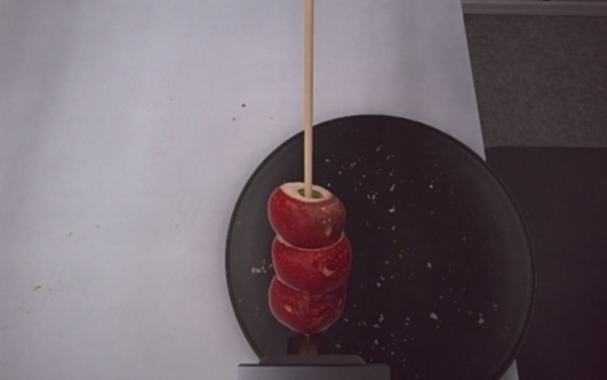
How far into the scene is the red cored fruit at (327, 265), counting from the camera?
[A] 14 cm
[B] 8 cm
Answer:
[A] 14 cm
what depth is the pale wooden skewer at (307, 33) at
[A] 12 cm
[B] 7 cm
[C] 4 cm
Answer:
[A] 12 cm
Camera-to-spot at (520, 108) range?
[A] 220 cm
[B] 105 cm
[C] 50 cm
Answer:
[B] 105 cm
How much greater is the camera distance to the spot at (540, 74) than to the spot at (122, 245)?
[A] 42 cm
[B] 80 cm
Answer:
[B] 80 cm
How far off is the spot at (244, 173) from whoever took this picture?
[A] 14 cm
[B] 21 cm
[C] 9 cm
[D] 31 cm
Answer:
[D] 31 cm
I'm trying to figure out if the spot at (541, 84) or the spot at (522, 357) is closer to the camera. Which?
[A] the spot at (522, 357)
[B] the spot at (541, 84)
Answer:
[A] the spot at (522, 357)
